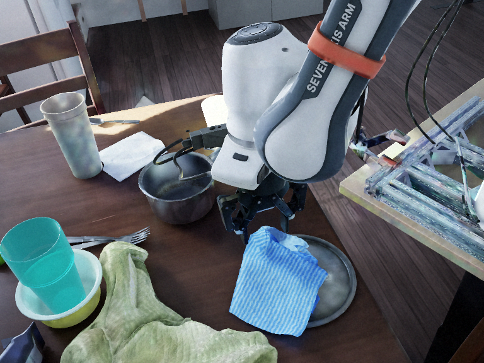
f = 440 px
Do you know how wide the blue towel @ (x=274, y=276) is? Tell me briefly.
Maybe 0.136m.
What's the z-distance of the white napkin @ (x=142, y=146) from the camera? Tell me briefly.
Close to 1.070m.
Judging by the image, how wide do you think the tall gray cup @ (x=70, y=140) is? Tell me briefly.
About 0.077m, judging by the image.
What depth does the camera see the blue towel @ (x=274, y=276) at? Tell me briefly.
Estimated at 0.704m.
